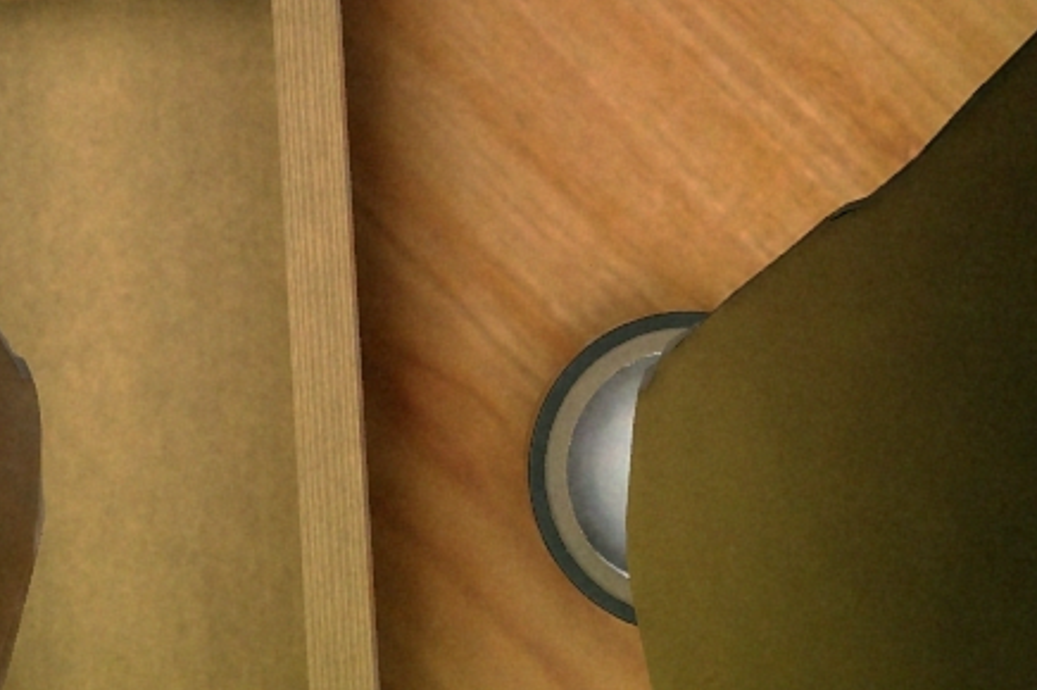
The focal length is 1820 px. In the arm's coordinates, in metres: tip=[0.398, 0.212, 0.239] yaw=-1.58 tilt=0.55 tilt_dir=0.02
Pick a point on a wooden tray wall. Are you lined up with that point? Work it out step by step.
Wooden tray wall: at (298, 5)
Going straight down, the gripper lands at: (382, 339)
Offset right in the image ≈ -0.009 m
Offset up in the image ≈ 0.042 m
Image right, in the arm's axes = (cos(yaw), sin(yaw)) = (cos(-1.58), sin(-1.58)) = (-0.009, -1.000)
Image up, in the arm's axes = (-sin(yaw), cos(yaw)) = (1.000, -0.009)
Move = offset right · image right + offset up · image up = -0.009 · (-0.009, -1.000) + 0.042 · (1.000, -0.009) = (0.042, 0.009) m
New position = tip + move = (0.398, 0.212) + (0.042, 0.009) = (0.440, 0.221) m
Length of the move = √(0.042² + 0.009²) = 0.043 m
Lined up (within 0.02 m)? 0.043 ≥ 0.02, so no
